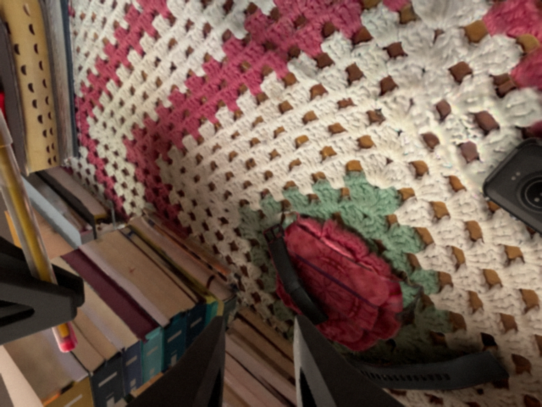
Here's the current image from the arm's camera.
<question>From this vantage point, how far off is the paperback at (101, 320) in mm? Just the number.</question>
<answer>303</answer>
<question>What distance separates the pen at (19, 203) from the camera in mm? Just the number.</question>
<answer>137</answer>
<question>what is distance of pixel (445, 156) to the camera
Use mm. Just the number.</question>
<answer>196</answer>
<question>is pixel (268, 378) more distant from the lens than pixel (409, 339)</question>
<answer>Yes.</answer>
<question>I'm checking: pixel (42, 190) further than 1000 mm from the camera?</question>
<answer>No.</answer>
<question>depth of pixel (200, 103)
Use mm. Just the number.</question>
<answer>302</answer>
